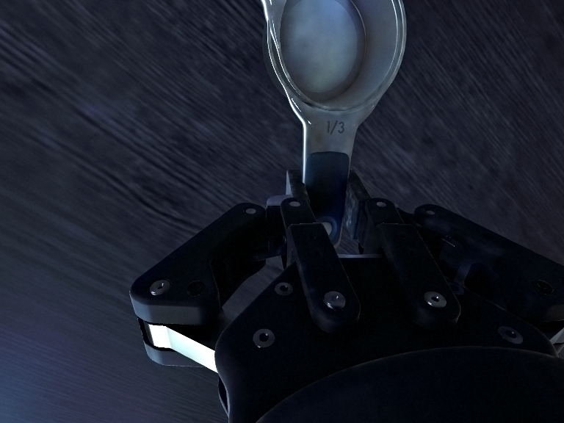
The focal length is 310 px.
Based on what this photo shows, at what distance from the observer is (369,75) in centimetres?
15.8

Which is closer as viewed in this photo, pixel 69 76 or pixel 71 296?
pixel 69 76

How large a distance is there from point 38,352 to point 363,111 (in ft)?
0.967

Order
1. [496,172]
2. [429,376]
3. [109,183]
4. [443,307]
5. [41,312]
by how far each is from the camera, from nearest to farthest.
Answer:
[429,376] < [443,307] < [109,183] < [41,312] < [496,172]

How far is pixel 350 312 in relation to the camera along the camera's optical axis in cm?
7.2

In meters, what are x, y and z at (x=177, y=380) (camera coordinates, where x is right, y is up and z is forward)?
(-0.094, -0.152, 0.275)

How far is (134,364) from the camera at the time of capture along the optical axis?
0.261 m

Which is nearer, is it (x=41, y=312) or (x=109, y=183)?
(x=109, y=183)

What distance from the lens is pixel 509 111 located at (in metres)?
0.249

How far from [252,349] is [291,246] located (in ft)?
0.130

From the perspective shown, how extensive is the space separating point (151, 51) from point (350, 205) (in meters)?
0.155

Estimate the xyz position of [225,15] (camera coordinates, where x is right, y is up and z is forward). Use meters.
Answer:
(-0.035, 0.122, 0.191)

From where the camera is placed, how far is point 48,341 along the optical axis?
0.787 feet

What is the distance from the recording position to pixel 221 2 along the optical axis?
0.188 m

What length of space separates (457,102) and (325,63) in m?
0.137

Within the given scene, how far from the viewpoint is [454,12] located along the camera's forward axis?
21.5 cm

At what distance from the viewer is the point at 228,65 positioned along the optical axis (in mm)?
200
